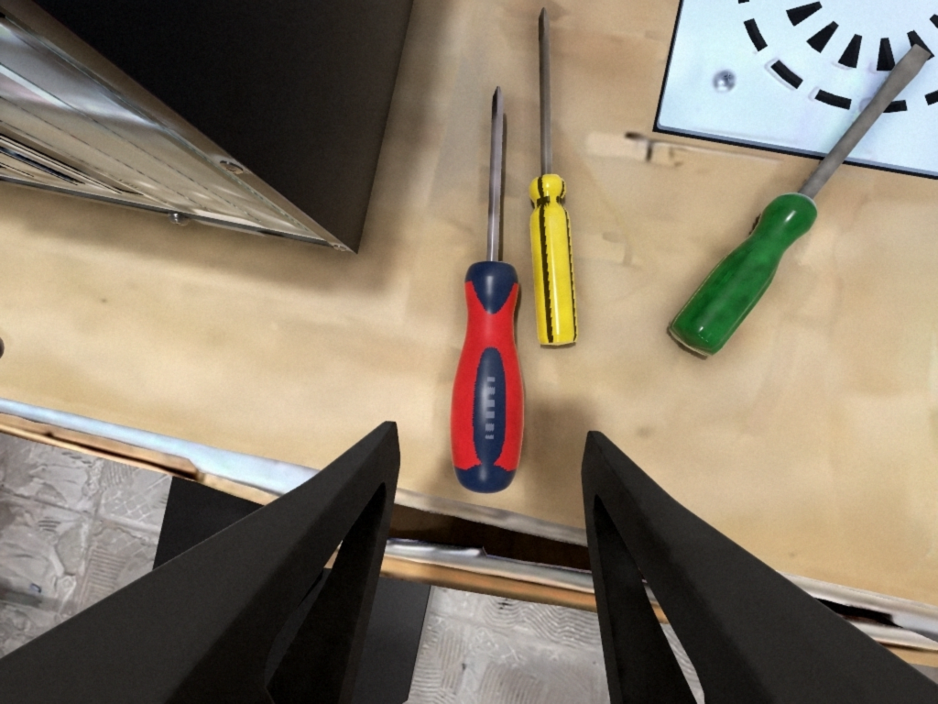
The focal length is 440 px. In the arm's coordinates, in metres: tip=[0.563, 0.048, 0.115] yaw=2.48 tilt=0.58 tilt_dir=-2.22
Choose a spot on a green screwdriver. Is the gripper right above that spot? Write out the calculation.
Green screwdriver: pixel (743, 275)
Going straight down, the gripper lands at: (493, 420)
Error right in the picture ≈ 0.091 m
Error up in the picture ≈ 0.057 m
Picture right, in the arm's axes = (cos(yaw), sin(yaw)) = (cos(2.48), sin(2.48)) = (-0.789, 0.614)
Picture up, in the arm's axes = (-sin(yaw), cos(yaw)) = (-0.614, -0.789)
Move = error right * picture right + error up * picture up = 0.091 * (-0.789, 0.614) + 0.057 * (-0.614, -0.789) = (-0.107, 0.011) m
New position = tip + move = (0.563, 0.048) + (-0.107, 0.011) = (0.456, 0.059) m
Distance to move = sqrt((-0.107)^2 + 0.011^2) = 0.108 m
Lined up (within 0.02 m)? 0.108 >= 0.02, so no
